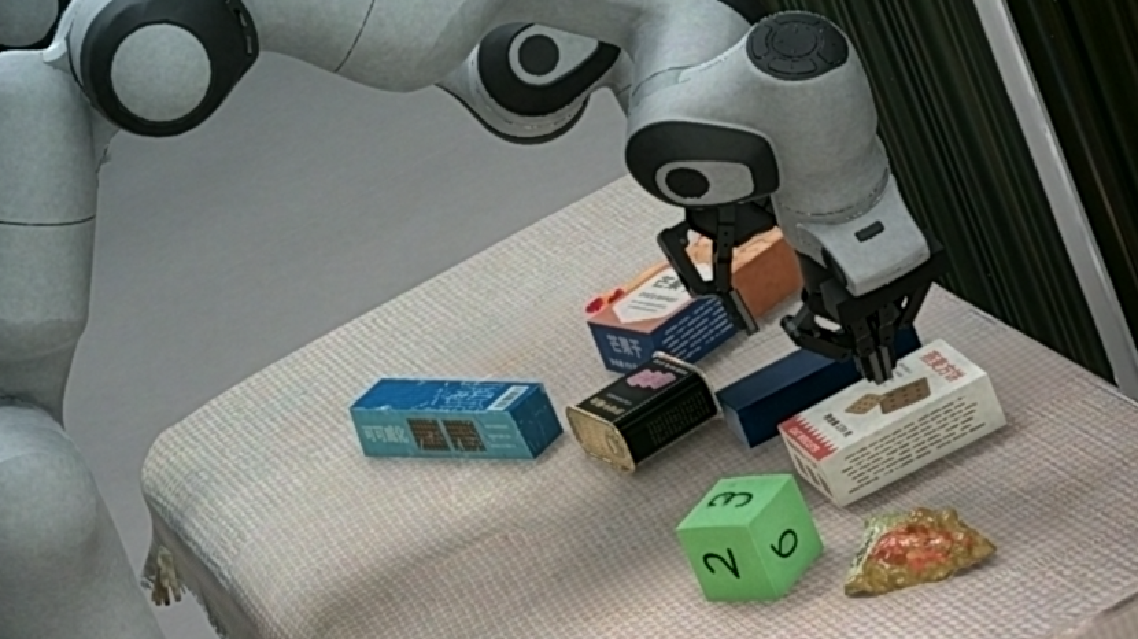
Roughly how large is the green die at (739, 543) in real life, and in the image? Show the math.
Physical size ≈ 9.8 cm
Endpoints: (691, 565), (810, 512)
Size in pixels = √((810 - 691)² + (565 - 512)²) = 130 px
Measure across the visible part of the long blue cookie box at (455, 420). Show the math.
Physical size ≈ 6.7 cm
Endpoints: (455, 459), (456, 379)
Size in pixels = √((456 - 455)² + (459 - 379)²) = 80 px
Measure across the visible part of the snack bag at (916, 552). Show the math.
Physical size ≈ 5.5 cm
Endpoints: (908, 514), (923, 584)
Size in pixels = √((923 - 908)² + (584 - 514)²) = 72 px
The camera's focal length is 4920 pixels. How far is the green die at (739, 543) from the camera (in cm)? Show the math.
Depth = focal length × physical size / size in pixels = 4920 × 9.8 / 130 = 370.9 cm
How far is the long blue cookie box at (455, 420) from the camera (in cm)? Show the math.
Depth = focal length × physical size / size in pixels = 4920 × 6.7 / 80 = 412.1 cm
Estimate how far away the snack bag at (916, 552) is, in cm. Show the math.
Depth = focal length × physical size / size in pixels = 4920 × 5.5 / 72 = 375.8 cm
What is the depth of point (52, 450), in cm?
339.6
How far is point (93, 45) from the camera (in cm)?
332.8
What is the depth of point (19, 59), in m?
3.395
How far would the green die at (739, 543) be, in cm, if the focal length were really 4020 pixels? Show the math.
Depth = focal length × physical size / size in pixels = 4020 × 9.8 / 130 = 303.0 cm
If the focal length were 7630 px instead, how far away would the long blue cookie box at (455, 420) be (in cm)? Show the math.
Depth = focal length × physical size / size in pixels = 7630 × 6.7 / 80 = 639.0 cm
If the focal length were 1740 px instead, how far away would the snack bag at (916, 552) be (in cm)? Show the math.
Depth = focal length × physical size / size in pixels = 1740 × 5.5 / 72 = 132.9 cm
